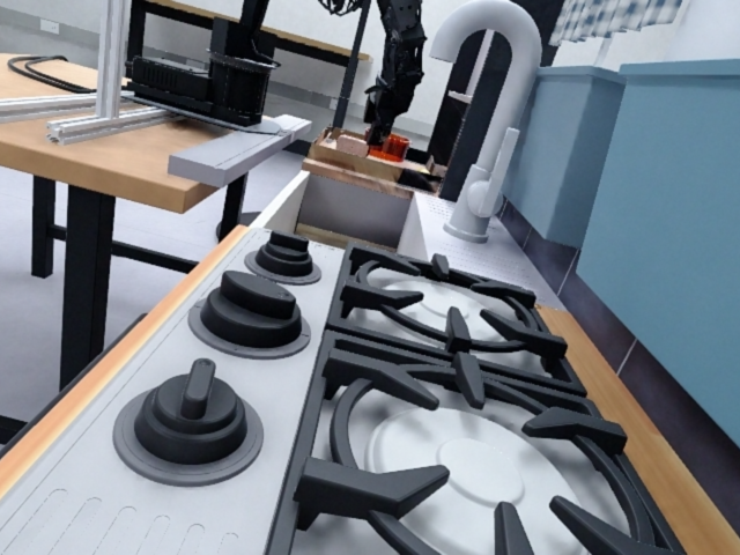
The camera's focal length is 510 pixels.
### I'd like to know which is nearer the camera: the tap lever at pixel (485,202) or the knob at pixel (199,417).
the knob

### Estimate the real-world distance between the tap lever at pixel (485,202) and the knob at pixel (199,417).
39.8 centimetres

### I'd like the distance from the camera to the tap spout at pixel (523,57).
49.1 centimetres

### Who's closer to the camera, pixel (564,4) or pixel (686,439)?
pixel (686,439)

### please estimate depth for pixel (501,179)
49.3 centimetres

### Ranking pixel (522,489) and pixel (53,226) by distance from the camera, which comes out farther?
pixel (53,226)

